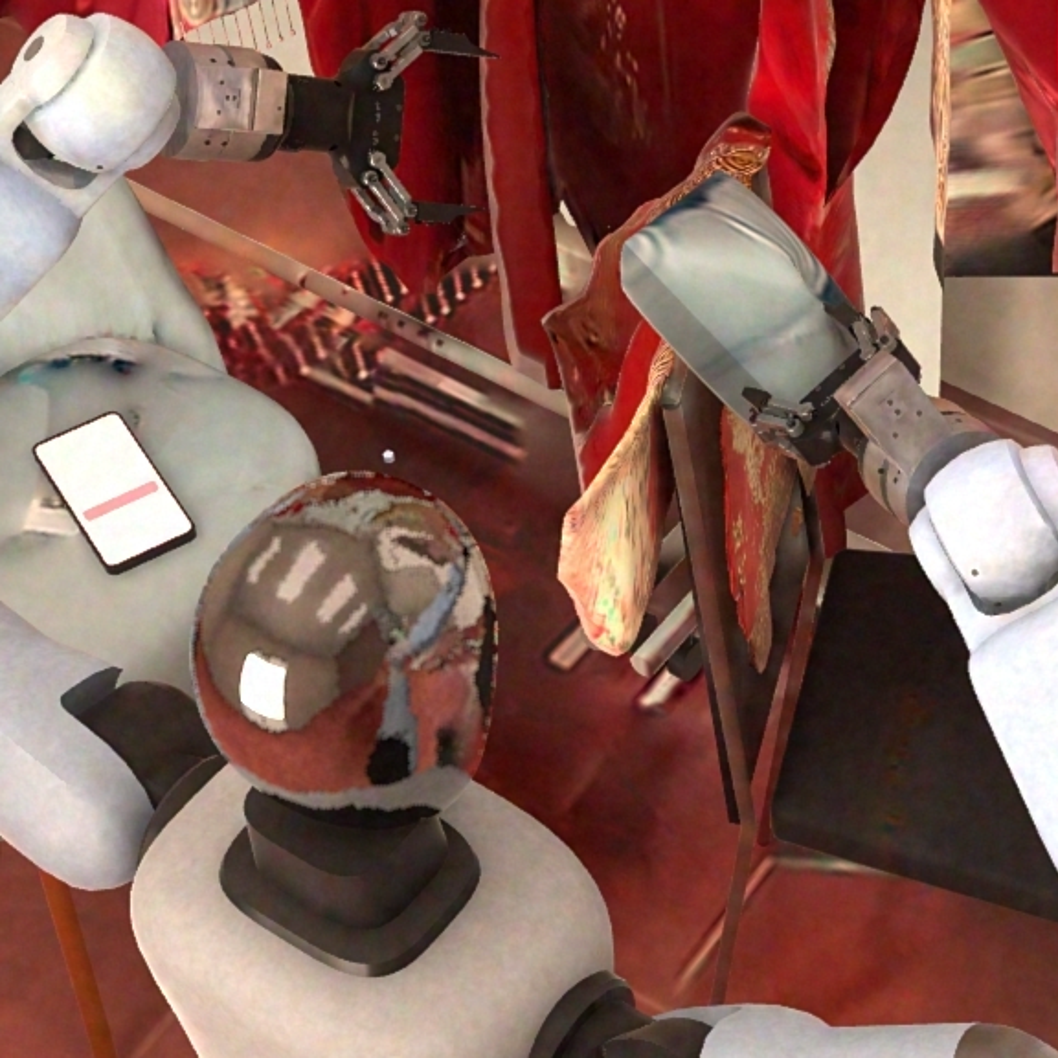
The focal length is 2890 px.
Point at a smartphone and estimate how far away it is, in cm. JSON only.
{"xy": [118, 498], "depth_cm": 254.1}
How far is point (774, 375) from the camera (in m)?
1.823
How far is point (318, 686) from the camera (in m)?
1.430
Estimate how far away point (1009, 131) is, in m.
2.118
